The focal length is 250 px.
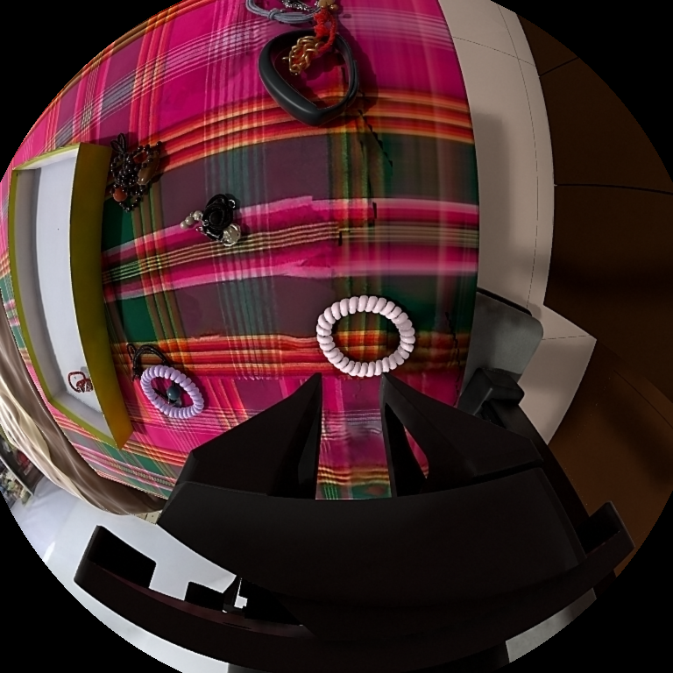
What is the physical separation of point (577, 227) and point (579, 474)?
115.9cm

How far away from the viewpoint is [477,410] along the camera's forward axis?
0.506 m

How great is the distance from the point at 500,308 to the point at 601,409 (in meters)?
0.913

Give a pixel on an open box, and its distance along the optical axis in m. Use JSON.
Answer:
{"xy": [56, 311], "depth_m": 0.148}

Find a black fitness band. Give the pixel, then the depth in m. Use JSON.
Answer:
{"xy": [266, 58], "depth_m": 0.069}

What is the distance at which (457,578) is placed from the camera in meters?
0.020

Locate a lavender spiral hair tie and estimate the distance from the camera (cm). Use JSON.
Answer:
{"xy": [192, 411], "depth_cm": 18.0}

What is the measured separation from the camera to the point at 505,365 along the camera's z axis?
0.548 m

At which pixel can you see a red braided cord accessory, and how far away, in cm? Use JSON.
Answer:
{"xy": [303, 58], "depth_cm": 7.2}

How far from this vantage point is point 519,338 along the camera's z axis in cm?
51.4

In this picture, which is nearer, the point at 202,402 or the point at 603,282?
the point at 202,402

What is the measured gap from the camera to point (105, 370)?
0.161 metres

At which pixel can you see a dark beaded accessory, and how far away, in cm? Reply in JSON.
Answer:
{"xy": [123, 179], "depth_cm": 9.6}

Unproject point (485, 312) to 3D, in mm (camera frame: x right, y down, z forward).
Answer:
(326, -53, 489)

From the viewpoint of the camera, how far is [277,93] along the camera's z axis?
8.1 centimetres

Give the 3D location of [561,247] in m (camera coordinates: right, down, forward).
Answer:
(0.657, -0.260, 0.507)

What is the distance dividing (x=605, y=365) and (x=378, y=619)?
1347mm

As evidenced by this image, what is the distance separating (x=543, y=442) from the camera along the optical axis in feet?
1.210

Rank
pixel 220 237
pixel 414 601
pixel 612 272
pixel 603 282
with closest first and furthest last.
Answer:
pixel 414 601
pixel 220 237
pixel 612 272
pixel 603 282

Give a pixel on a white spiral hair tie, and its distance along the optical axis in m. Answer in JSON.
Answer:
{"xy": [400, 324], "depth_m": 0.145}

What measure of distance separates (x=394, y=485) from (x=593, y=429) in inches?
53.92

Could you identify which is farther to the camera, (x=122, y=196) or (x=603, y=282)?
(x=603, y=282)

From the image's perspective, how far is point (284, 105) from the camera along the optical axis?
87 mm
